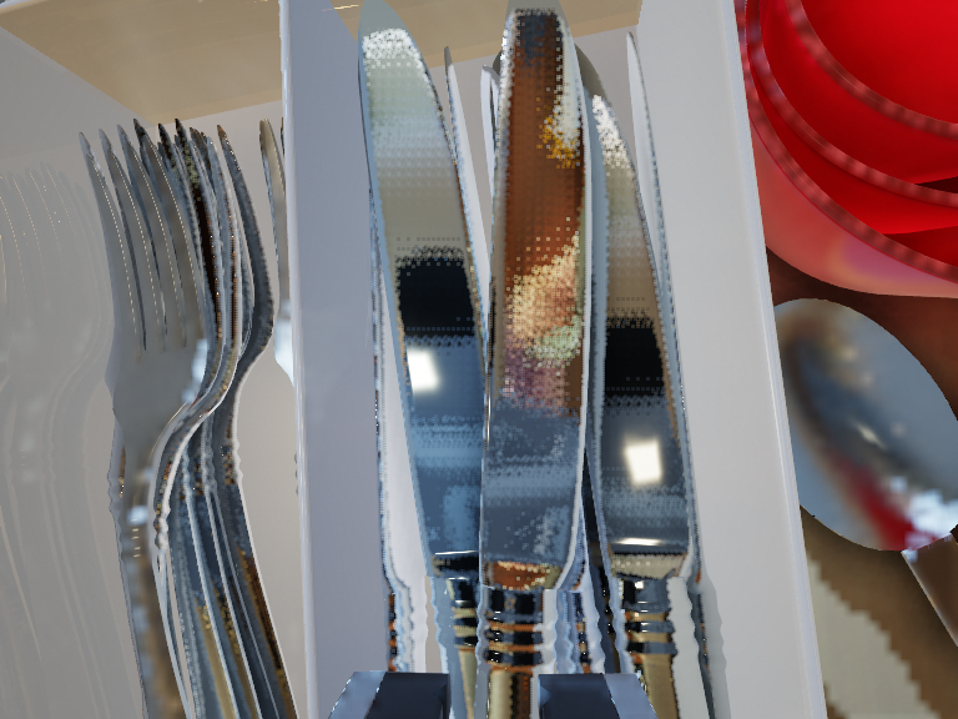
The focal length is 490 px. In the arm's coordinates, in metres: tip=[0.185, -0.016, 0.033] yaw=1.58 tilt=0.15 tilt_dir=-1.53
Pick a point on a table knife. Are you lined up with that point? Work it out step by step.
Table knife: at (532, 377)
Where the gripper would land: (505, 672)
Offset right in the image ≈ 0.006 m
Offset up in the image ≈ 0.054 m
Image right, in the arm's axes = (cos(yaw), sin(yaw)) = (cos(1.58), sin(1.58)) = (-0.009, 1.000)
Image up, in the arm's axes = (-sin(yaw), cos(yaw)) = (-1.000, -0.009)
Move = offset right × image right + offset up × image up = 0.006 × (-0.009, 1.000) + 0.054 × (-1.000, -0.009) = (-0.054, 0.006) m
Goal = tip + move = (0.185, -0.016) + (-0.054, 0.006) = (0.131, -0.010) m
Length of the move = √((-0.054)² + 0.006²) = 0.054 m
Lined up (within 0.02 m)? 0.054 ≥ 0.02, so no
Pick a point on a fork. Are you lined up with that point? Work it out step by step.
Fork: at (162, 393)
Where the gripper would land: (505, 672)
Offset right in the image ≈ -0.076 m
Offset up in the image ≈ 0.052 m
Image right, in the arm's axes = (cos(yaw), sin(yaw)) = (cos(1.58), sin(1.58)) = (-0.009, 1.000)
Image up, in the arm's axes = (-sin(yaw), cos(yaw)) = (-1.000, -0.009)
Move = offset right × image right + offset up × image up = -0.076 × (-0.009, 1.000) + 0.052 × (-1.000, -0.009) = (-0.051, -0.076) m
Goal = tip + move = (0.185, -0.016) + (-0.051, -0.076) = (0.134, -0.092) m
Length of the move = √((-0.051)² + (-0.076)²) = 0.092 m
Lined up (within 0.02 m)? 0.092 ≥ 0.02, so no
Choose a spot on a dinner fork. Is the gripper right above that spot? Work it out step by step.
Dinner fork: at (241, 542)
Where the gripper would land: (505, 672)
Offset right in the image ≈ -0.065 m
Offset up in the image ≈ 0.017 m
Image right, in the arm's axes = (cos(yaw), sin(yaw)) = (cos(1.58), sin(1.58)) = (-0.009, 1.000)
Image up, in the arm's axes = (-sin(yaw), cos(yaw)) = (-1.000, -0.009)
Move = offset right × image right + offset up × image up = -0.065 × (-0.009, 1.000) + 0.017 × (-1.000, -0.009) = (-0.016, -0.065) m
Goal = tip + move = (0.185, -0.016) + (-0.016, -0.065) = (0.169, -0.081) m
Length of the move = √((-0.016)² + (-0.065)²) = 0.067 m
Lined up (within 0.02 m)? 0.067 ≥ 0.02, so no
